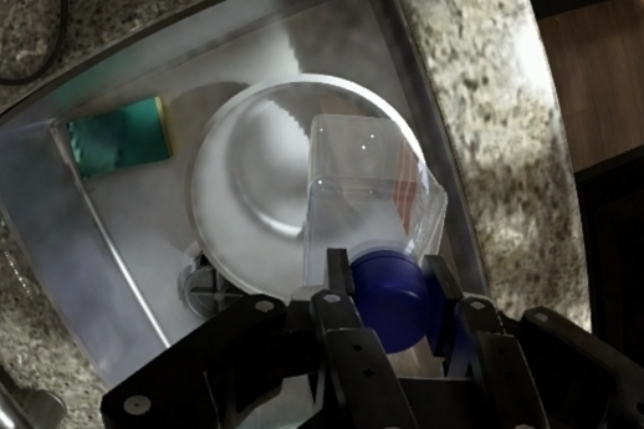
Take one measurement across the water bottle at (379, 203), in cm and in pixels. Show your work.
Physical size: about 5.7 cm
Endpoints: (307, 199), (446, 207)
Size in pixels = sqrt((446 - 307)^2 + (207 - 199)^2) = 139 px
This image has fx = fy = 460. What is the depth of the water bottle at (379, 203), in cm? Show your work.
Depth = focal length * physical size / size in pixels = 460 * 5.7 / 139 = 18.9 cm
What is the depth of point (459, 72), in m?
0.303
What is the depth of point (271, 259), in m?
0.450
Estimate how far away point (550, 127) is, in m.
0.315
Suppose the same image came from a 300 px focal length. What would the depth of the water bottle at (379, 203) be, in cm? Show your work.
Depth = focal length * physical size / size in pixels = 300 * 5.7 / 139 = 12.3 cm
